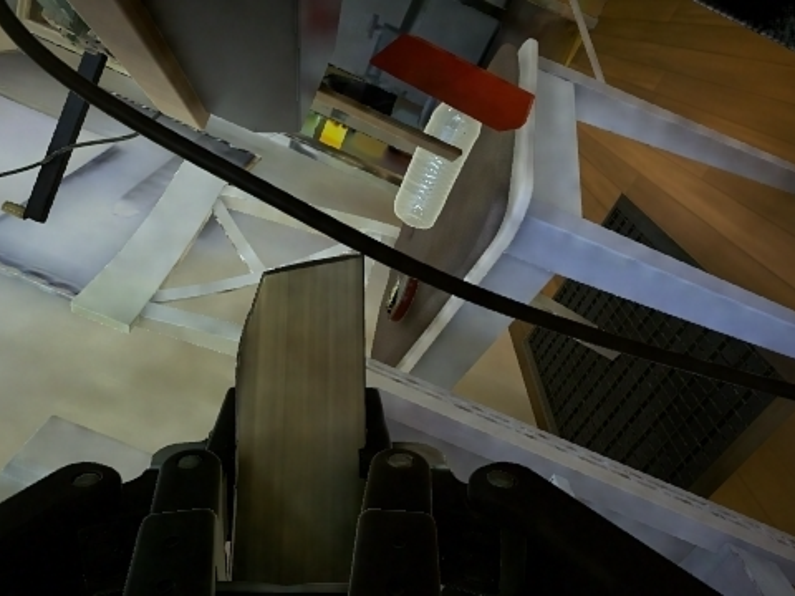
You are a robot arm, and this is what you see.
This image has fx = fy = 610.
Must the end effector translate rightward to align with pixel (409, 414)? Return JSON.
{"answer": true}

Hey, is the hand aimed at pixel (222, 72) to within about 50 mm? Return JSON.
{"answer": false}

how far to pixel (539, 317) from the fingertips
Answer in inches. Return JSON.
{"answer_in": 5.2}

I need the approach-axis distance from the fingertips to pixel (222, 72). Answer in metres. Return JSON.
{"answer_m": 0.123}

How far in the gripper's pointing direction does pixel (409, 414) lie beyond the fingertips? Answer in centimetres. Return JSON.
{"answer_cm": 38.0}

